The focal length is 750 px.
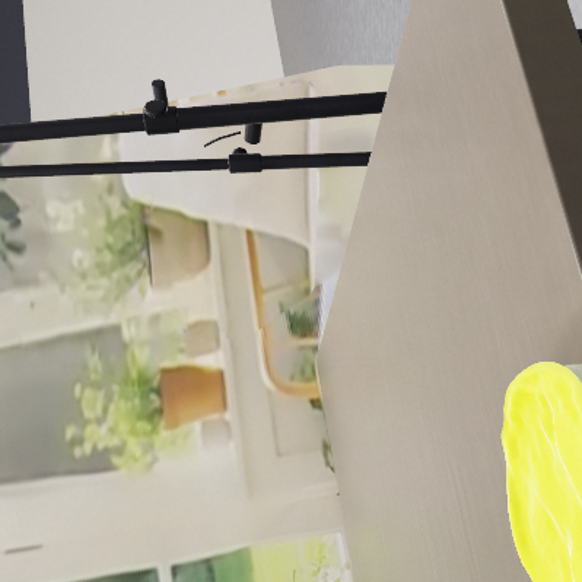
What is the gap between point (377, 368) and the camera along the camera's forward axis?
1.876 feet

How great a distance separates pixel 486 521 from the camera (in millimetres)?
347

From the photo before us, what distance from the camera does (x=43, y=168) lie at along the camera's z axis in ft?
3.079

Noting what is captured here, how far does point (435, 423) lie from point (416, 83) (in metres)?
0.187

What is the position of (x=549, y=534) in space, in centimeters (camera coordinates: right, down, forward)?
(8.2, 7.8, 22.8)

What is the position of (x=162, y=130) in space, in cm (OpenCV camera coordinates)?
(-15.6, -19.8, 96.4)

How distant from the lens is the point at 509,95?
0.855 ft

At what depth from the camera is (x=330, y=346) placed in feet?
2.704

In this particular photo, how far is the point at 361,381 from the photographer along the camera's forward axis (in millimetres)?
653

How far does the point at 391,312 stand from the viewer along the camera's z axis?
49.6cm

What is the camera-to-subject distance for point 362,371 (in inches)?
25.16

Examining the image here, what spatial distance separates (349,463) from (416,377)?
14.64 inches

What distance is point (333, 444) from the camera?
3.009 ft

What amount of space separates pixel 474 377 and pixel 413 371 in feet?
0.388

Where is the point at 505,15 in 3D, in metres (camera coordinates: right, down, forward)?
(0.075, -0.096, 0.256)
